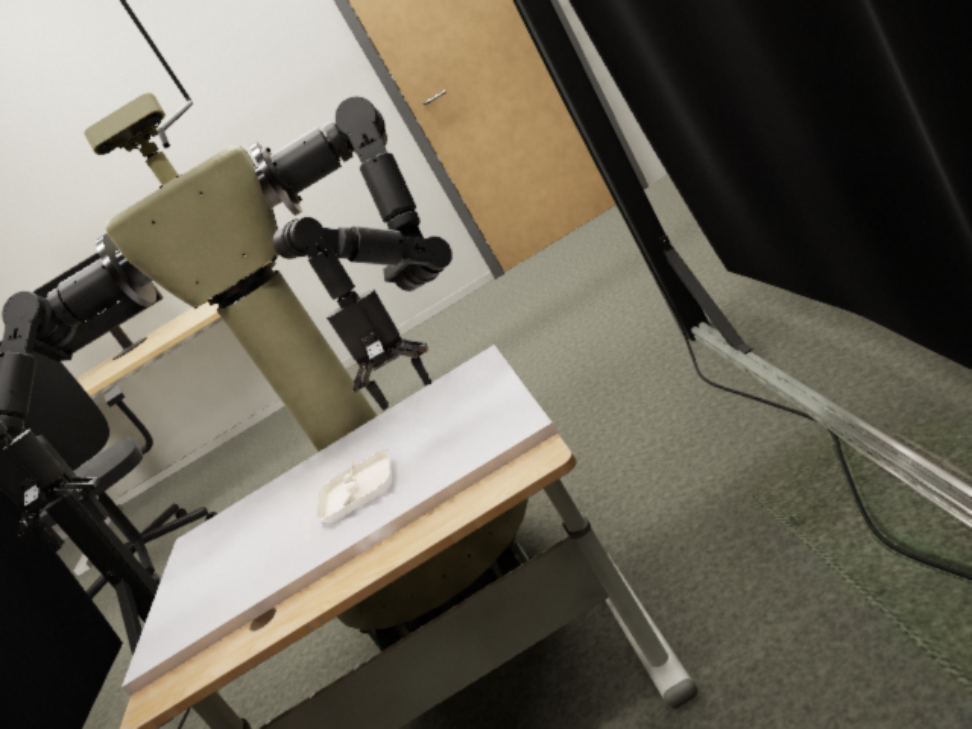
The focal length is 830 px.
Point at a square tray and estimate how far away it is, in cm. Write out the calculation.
Pixel: (380, 473)
Edges: (317, 509), (390, 466)
Size in pixels = sqrt((390 - 317)^2 + (509 - 466)^2) = 85 px
Actual size ≈ 14.9 cm
Depth = focal length * actual size / size in pixels = 830 * 14.9 / 85 = 145.5 cm
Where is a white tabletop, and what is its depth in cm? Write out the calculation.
Pixel: (224, 594)
Edges: (146, 622), (525, 388)
Size in pixels = sqrt((525 - 146)^2 + (622 - 388)^2) = 445 px
Actual size ≈ 80.2 cm
Depth = focal length * actual size / size in pixels = 830 * 80.2 / 445 = 149.6 cm
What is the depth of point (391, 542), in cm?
132.2
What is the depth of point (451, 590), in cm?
181.3
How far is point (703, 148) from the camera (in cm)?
220.9
